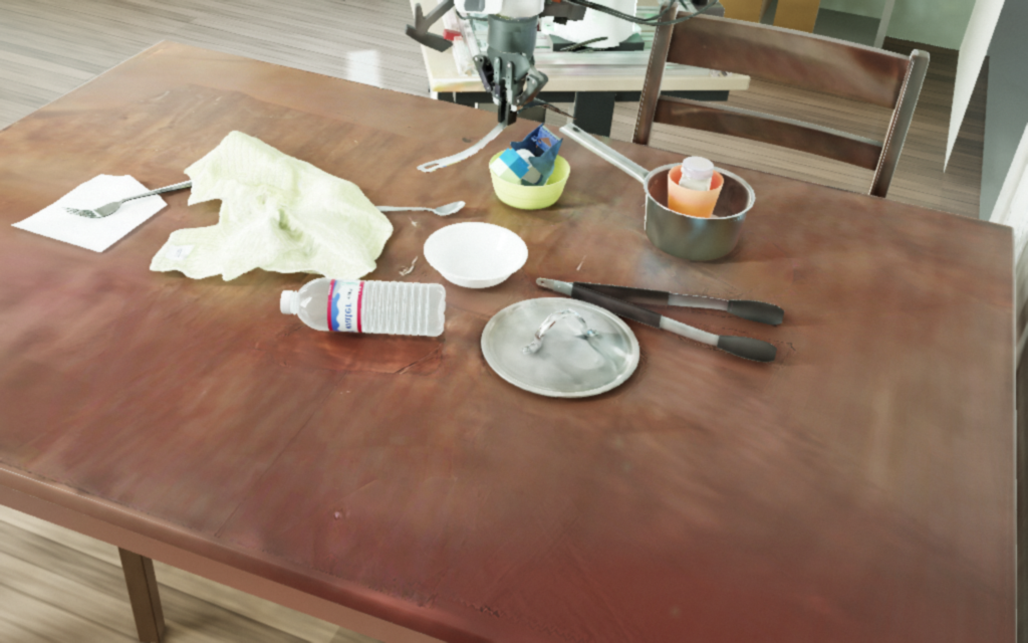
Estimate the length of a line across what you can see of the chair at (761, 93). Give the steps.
Physical size: about 41.8 cm
Edges: (646, 68), (909, 125)
Size in the image = sqrt((909 - 646)^2 + (125 - 68)^2) = 269 px
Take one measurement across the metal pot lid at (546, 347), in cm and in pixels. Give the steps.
Physical size: about 19.2 cm
Edges: (481, 347), (639, 347)
Size in the image = 639 - 481 = 158 px
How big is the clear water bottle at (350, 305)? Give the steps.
Physical size: about 18.6 cm
Edges: (290, 302), (444, 310)
Size in the image = sqrt((444 - 290)^2 + (310 - 302)^2) = 154 px
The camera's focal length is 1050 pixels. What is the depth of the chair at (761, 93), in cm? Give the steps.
Distance = focal length * physical size / size in the image = 1050 * 41.8 / 269 = 163.2 cm
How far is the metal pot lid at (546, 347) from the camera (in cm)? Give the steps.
Distance = focal length * physical size / size in the image = 1050 * 19.2 / 158 = 127.6 cm
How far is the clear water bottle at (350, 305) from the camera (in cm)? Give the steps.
Distance = focal length * physical size / size in the image = 1050 * 18.6 / 154 = 126.8 cm
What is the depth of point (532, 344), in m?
1.261
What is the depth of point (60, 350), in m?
1.229
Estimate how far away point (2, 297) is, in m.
1.302
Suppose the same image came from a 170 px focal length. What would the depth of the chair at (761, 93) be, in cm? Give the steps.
Distance = focal length * physical size / size in the image = 170 * 41.8 / 269 = 26.4 cm
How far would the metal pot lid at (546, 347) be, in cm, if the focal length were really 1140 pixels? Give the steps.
Distance = focal length * physical size / size in the image = 1140 * 19.2 / 158 = 138.5 cm
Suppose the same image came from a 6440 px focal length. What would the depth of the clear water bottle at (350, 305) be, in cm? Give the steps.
Distance = focal length * physical size / size in the image = 6440 * 18.6 / 154 = 777.8 cm
